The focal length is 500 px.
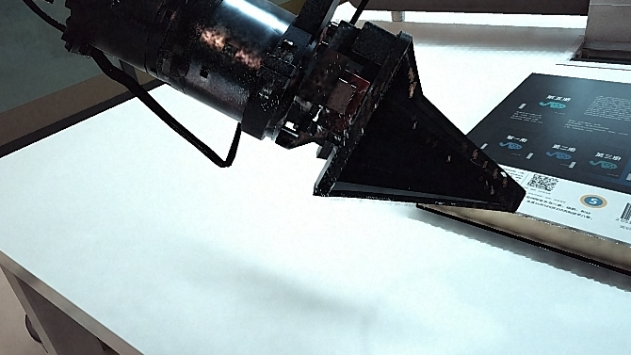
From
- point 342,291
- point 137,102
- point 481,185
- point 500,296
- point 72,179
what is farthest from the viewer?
point 137,102

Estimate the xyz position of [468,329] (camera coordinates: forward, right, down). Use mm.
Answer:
(289, 87, 85)

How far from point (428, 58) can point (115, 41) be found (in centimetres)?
54.0

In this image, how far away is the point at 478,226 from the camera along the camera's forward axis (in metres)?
0.360

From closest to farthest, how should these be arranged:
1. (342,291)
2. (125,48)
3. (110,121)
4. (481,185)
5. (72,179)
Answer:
(481,185) < (125,48) < (342,291) < (72,179) < (110,121)

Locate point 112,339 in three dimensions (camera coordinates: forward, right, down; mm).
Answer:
(335, -133, 106)

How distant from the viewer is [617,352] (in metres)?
0.263

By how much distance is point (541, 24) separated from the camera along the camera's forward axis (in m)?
0.747

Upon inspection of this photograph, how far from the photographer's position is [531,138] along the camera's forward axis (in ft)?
1.344

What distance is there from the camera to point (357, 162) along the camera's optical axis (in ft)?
0.615

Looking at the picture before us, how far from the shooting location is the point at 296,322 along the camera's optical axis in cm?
31.1

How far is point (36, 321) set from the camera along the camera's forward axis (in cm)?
64.3

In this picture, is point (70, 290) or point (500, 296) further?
point (70, 290)

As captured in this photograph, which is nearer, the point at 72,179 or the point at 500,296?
the point at 500,296

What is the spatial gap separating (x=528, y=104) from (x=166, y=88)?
507 millimetres

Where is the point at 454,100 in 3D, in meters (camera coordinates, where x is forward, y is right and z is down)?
(0.554, 0.157, -0.088)

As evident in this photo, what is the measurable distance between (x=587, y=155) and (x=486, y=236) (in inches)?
4.21

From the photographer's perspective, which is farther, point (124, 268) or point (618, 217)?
point (124, 268)

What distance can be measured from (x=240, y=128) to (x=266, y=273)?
148mm

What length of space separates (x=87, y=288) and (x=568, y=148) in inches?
14.93

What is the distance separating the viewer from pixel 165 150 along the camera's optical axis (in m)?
0.549

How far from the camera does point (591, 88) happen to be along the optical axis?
475 millimetres

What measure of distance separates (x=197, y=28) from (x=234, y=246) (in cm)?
21.3
